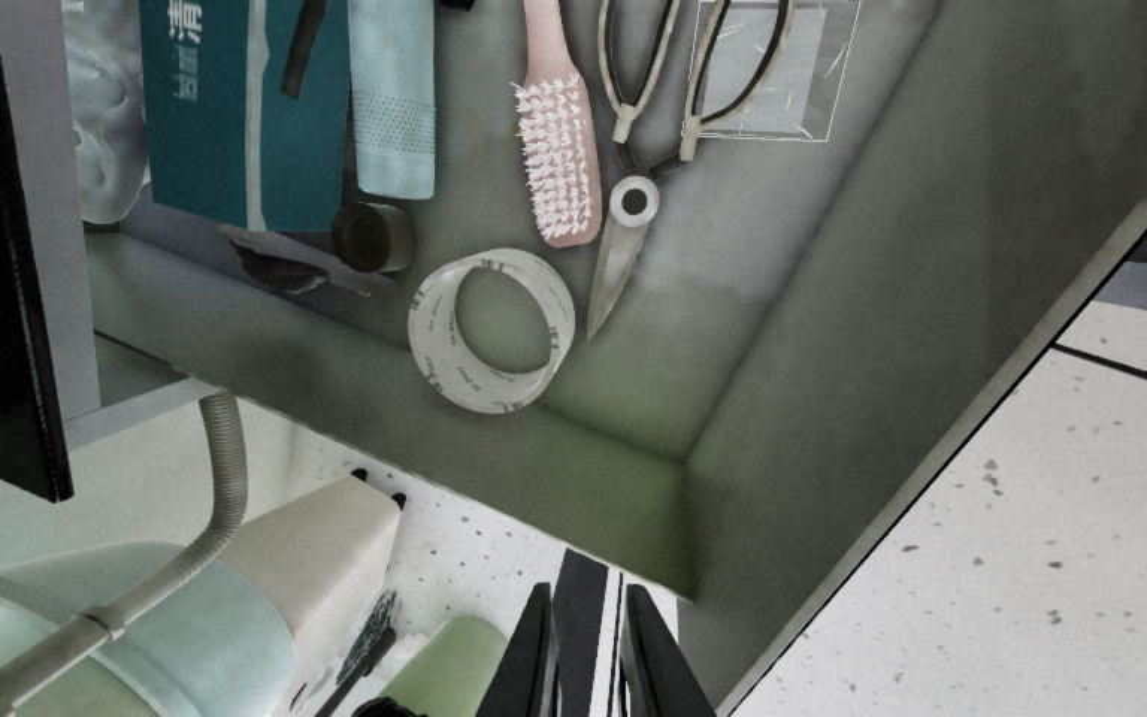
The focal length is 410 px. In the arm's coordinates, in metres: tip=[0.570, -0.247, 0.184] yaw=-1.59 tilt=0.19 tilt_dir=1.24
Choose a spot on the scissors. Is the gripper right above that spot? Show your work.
Scissors: at (633, 217)
Spot straight below the gripper: (628, 363)
Gap right in the picture ~ 0.000 m
Gap up in the picture ~ 0.080 m
Picture right, in the arm's axes = (cos(yaw), sin(yaw)) = (cos(-1.59), sin(-1.59)) = (-0.019, -1.000)
Picture up, in the arm's axes = (-sin(yaw), cos(yaw)) = (1.000, -0.019)
Move = gap right * picture right + gap up * picture up = 0.000 * (-0.019, -1.000) + 0.080 * (1.000, -0.019) = (0.080, -0.002) m
Target = tip + move = (0.570, -0.247) + (0.080, -0.002) = (0.650, -0.249) m
Distance to move = sqrt(0.080**2 + (-0.002)**2) = 0.080 m
Lined up (within 0.02 m)? 0.080 >= 0.02, so no
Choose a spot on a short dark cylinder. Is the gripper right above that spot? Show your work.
Short dark cylinder: at (381, 226)
Spot straight below the gripper: (628, 363)
Gap right in the picture ~ -0.129 m
Gap up in the picture ~ 0.076 m
Picture right, in the arm's axes = (cos(yaw), sin(yaw)) = (cos(-1.59), sin(-1.59)) = (-0.019, -1.000)
Picture up, in the arm's axes = (-sin(yaw), cos(yaw)) = (1.000, -0.019)
Move = gap right * picture right + gap up * picture up = -0.129 * (-0.019, -1.000) + 0.076 * (1.000, -0.019) = (0.078, 0.128) m
Target = tip + move = (0.570, -0.247) + (0.078, 0.128) = (0.648, -0.119) m
Distance to move = sqrt(0.078**2 + 0.128**2) = 0.150 m
Lined up (within 0.02 m)? 0.150 >= 0.02, so no
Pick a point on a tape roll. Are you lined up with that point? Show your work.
Tape roll: at (427, 314)
Spot straight below the gripper: (628, 363)
Gap right in the picture ~ -0.105 m
Gap up in the picture ~ 0.032 m
Picture right, in the arm's axes = (cos(yaw), sin(yaw)) = (cos(-1.59), sin(-1.59)) = (-0.019, -1.000)
Picture up, in the arm's axes = (-sin(yaw), cos(yaw)) = (1.000, -0.019)
Move = gap right * picture right + gap up * picture up = -0.105 * (-0.019, -1.000) + 0.032 * (1.000, -0.019) = (0.034, 0.104) m
Target = tip + move = (0.570, -0.247) + (0.034, 0.104) = (0.604, -0.143) m
Distance to move = sqrt(0.034**2 + 0.104**2) = 0.109 m
Lined up (within 0.02 m)? 0.109 >= 0.02, so no
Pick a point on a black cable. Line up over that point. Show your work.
Black cable: at (294, 75)
Spot straight below the gripper: (628, 363)
Gap right in the picture ~ -0.136 m
Gap up in the picture ~ 0.133 m
Picture right, in the arm's axes = (cos(yaw), sin(yaw)) = (cos(-1.59), sin(-1.59)) = (-0.019, -1.000)
Picture up, in the arm's axes = (-sin(yaw), cos(yaw)) = (1.000, -0.019)
Move = gap right * picture right + gap up * picture up = -0.136 * (-0.019, -1.000) + 0.133 * (1.000, -0.019) = (0.136, 0.133) m
Target = tip + move = (0.570, -0.247) + (0.136, 0.133) = (0.706, -0.114) m
Distance to move = sqrt(0.136**2 + 0.133**2) = 0.190 m
Lined up before the move (within 0.02 m)? 0.190 >= 0.02, so no
